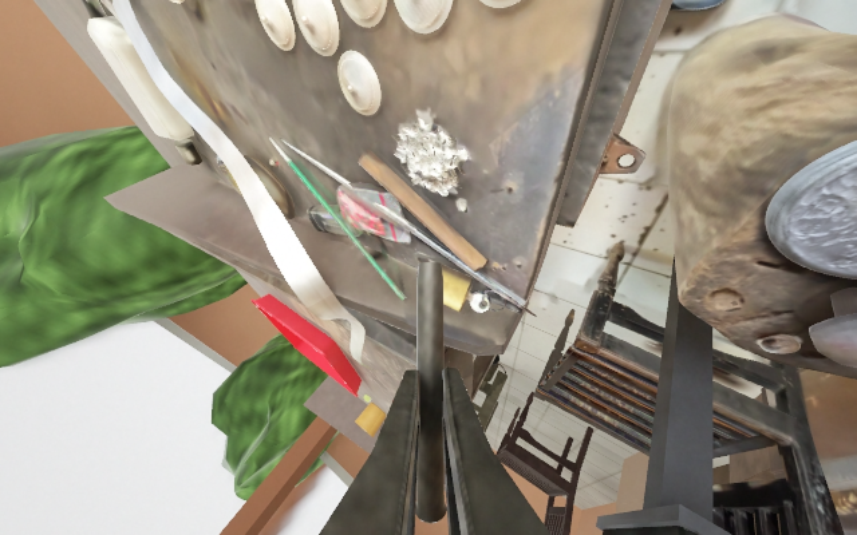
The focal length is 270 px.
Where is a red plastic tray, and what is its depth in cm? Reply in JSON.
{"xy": [280, 317], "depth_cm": 58.9}
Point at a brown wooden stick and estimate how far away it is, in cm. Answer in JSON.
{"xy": [450, 237], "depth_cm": 16.5}
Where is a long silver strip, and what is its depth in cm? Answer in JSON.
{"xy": [293, 264], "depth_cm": 21.0}
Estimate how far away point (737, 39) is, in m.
0.453
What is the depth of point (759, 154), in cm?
23.2
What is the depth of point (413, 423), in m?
0.070
